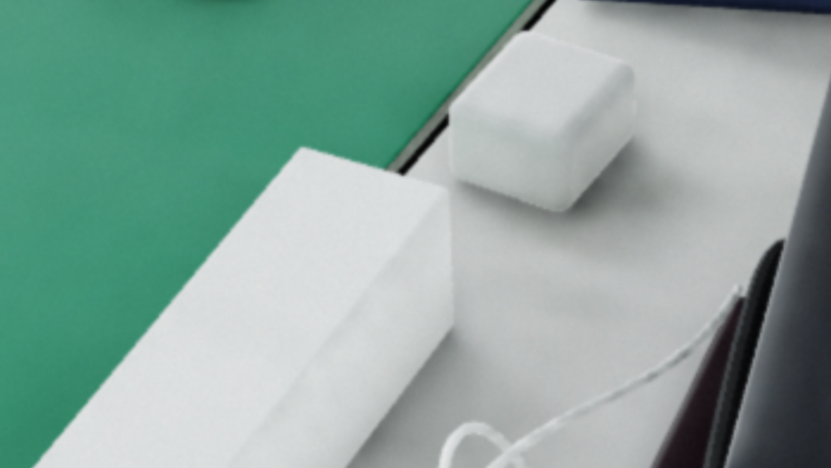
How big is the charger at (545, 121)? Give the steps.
Real span: about 5.1 cm
Opposite edges: (461, 93), (621, 147)
Span in the image = sqrt((621 - 461)^2 + (147 - 93)^2) = 169 px
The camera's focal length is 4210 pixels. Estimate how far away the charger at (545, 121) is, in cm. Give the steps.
Depth = focal length * real span / span in the image = 4210 * 5.1 / 169 = 127.0 cm
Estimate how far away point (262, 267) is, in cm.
111.6
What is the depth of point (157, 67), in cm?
125.9
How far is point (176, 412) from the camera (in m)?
1.073
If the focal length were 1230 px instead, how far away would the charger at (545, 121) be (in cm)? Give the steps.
Depth = focal length * real span / span in the image = 1230 * 5.1 / 169 = 37.1 cm
